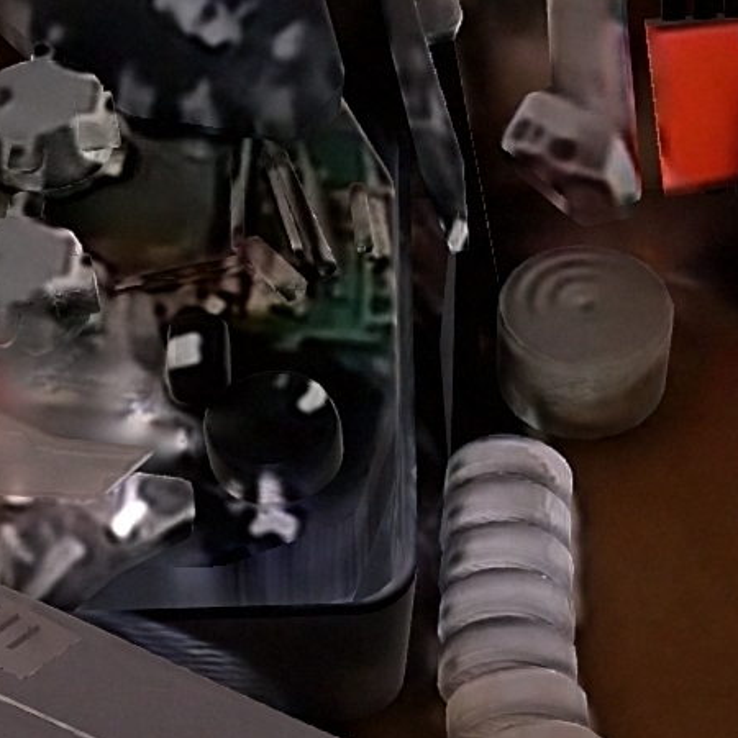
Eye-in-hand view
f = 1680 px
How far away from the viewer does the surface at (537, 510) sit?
Roughly 361 millimetres.
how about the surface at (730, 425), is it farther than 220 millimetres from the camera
Yes.
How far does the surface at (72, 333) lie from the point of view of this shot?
Roughly 334 millimetres.
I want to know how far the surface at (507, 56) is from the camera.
Roughly 436 millimetres.
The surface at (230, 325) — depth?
Roughly 349 millimetres.
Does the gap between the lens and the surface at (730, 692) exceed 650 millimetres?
No.
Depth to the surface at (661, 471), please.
Roughly 402 millimetres.
